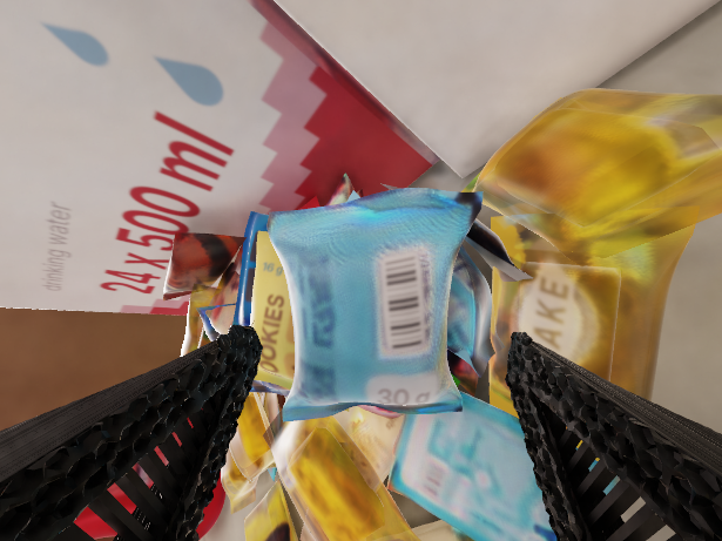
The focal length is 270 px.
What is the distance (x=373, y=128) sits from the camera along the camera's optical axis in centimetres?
17.0

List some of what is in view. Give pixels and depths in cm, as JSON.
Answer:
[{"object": "light blue puffed packet", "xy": [397, 309], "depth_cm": 9.4}]

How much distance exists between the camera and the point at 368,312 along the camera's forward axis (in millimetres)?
95

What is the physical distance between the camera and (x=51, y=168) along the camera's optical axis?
0.490ft

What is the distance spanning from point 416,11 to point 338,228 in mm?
89

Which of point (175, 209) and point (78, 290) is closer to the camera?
point (175, 209)

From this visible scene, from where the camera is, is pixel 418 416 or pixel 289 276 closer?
pixel 289 276

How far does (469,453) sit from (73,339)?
589 millimetres

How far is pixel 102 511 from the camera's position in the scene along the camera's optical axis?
0.175 ft

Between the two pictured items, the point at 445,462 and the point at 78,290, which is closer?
the point at 445,462

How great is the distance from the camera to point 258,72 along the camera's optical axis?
0.430ft

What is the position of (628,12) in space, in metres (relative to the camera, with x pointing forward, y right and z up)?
(0.116, 0.117, 0.113)

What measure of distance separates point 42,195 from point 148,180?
0.059 metres

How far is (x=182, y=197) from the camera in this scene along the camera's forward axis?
18.3 centimetres

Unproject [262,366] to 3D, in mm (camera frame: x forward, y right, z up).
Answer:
(135, -49, -48)

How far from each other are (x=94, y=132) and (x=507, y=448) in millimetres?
261

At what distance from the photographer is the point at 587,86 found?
145 millimetres

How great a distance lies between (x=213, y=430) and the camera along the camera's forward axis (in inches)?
3.11
